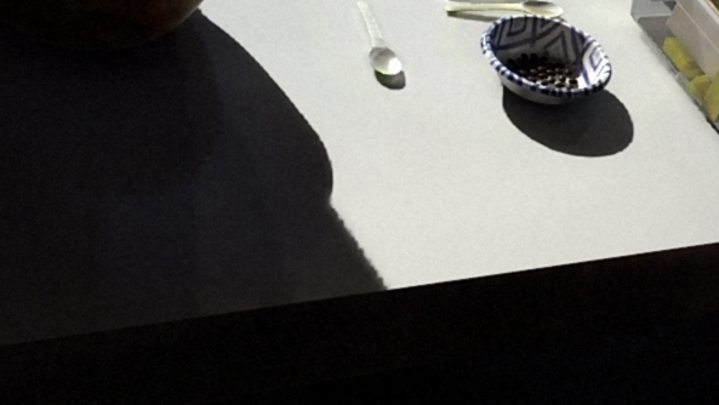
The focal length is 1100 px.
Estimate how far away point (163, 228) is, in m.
0.984
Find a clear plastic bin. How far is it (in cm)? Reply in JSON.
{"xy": [714, 53], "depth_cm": 121.5}
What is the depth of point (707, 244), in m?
1.113
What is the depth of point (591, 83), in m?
1.239
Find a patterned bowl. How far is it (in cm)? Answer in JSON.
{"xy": [542, 33], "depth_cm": 127.9}
